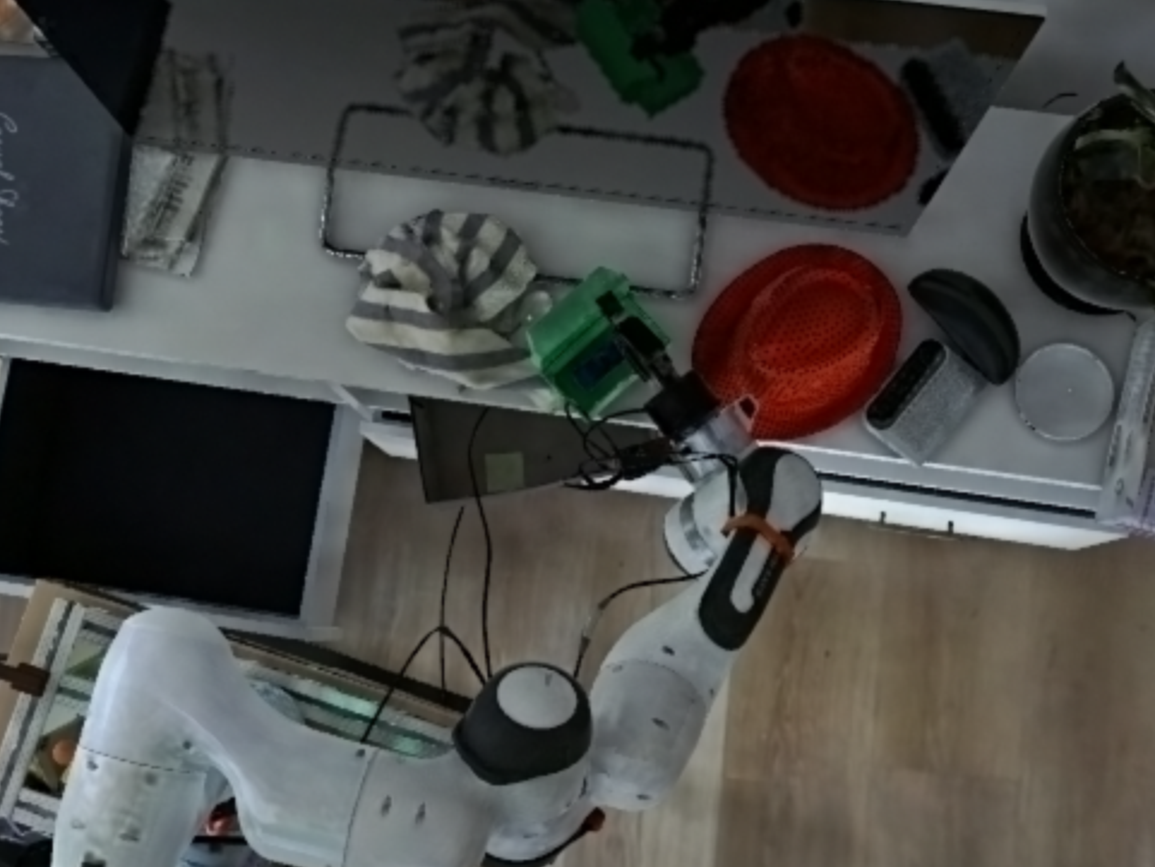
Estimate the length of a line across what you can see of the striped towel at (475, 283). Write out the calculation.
Real size ≈ 20.4 cm
Edges: (447, 376), (496, 218)
Size in the image = √((496 − 447)² + (376 − 218)²) = 165 px
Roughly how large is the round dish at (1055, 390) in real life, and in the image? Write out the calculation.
Real size ≈ 11.7 cm
Edges: (1013, 391), (1114, 391)
Size in the image = 1114 − 1013 = 101 px
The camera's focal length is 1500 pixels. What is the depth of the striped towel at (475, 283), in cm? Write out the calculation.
Distance from the camera = focal length × real size / size in the image = 1500 × 20.4 / 165 = 185.5 cm
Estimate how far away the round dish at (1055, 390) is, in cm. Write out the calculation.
Distance from the camera = focal length × real size / size in the image = 1500 × 11.7 / 101 = 173.8 cm
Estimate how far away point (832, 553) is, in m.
2.364
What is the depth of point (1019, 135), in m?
1.831
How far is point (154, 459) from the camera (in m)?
2.265
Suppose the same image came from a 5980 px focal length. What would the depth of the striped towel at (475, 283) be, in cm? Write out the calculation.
Distance from the camera = focal length × real size / size in the image = 5980 × 20.4 / 165 = 739.3 cm
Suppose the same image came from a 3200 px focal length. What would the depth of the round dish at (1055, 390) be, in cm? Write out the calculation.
Distance from the camera = focal length × real size / size in the image = 3200 × 11.7 / 101 = 370.7 cm
